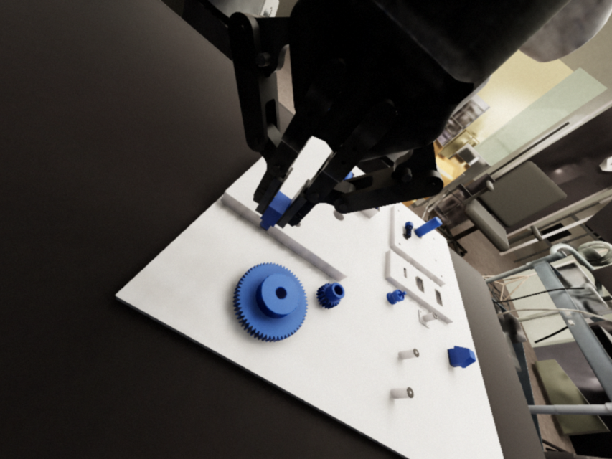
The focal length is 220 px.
range to the large blue gear at 270,289	17.1 centimeters.
the blue block at 274,215 behind the spot at 336,117 (depth)	5.3 centimeters.
line length the large blue gear at 270,289 to the blue block at 274,215	5.7 centimeters.
the spot at 592,340 camera distance	77.8 centimeters.
direct distance the spot at 356,87–the spot at 592,340	124.7 centimeters.
